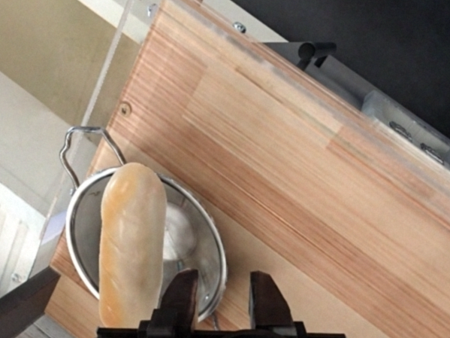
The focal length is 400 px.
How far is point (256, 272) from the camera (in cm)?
19.4
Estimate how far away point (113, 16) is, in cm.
28.3
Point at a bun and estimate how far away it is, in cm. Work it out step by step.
Position in the image: (134, 249)
Opposite edges: (99, 244), (163, 247)
Size in pixels = √((163 - 99)² + (247 - 244)²) = 64 px
True size ≈ 3.0 cm
Distance = focal length · true size / size in pixels = 400 · 3.0 / 64 = 18.8 cm
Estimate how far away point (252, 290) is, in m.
0.177
